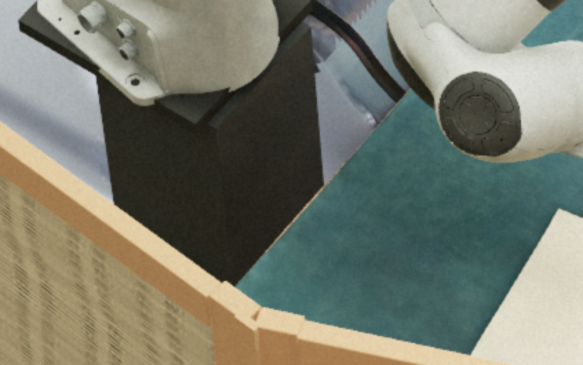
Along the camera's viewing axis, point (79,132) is 4.96 m out.
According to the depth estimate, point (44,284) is 3.40 m from the camera.
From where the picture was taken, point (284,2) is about 4.57 m away.
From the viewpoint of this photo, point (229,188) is 4.60 m away.
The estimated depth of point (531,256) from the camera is 4.40 m.
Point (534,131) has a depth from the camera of 4.03 m.
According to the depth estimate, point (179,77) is 4.50 m from the camera.
